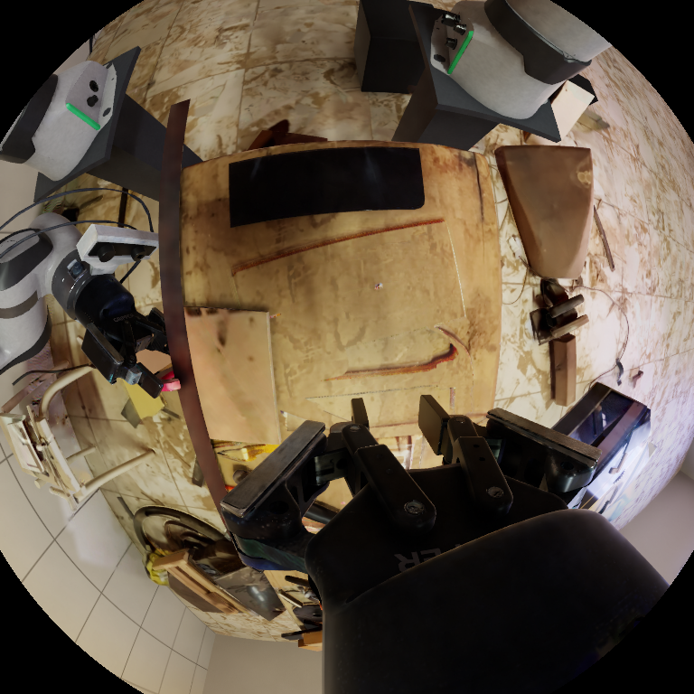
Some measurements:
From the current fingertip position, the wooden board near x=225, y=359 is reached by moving 5.7 inches to the left, 0.3 inches up and 4.0 inches forward.
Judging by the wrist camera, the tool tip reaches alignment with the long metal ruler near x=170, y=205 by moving up.
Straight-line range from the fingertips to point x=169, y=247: 10.1 inches.
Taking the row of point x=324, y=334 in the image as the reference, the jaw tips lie below it.
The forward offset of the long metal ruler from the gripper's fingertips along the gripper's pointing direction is 3.7 inches.
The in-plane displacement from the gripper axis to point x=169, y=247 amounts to 8.0 inches to the left and 4.9 inches up.
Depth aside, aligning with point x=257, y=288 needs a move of 4.3 inches to the left and 3.0 inches up.
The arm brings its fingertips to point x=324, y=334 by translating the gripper 1.7 inches to the left, 1.2 inches up and 4.5 inches forward.
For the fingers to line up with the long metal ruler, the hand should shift 8.0 inches to the left.
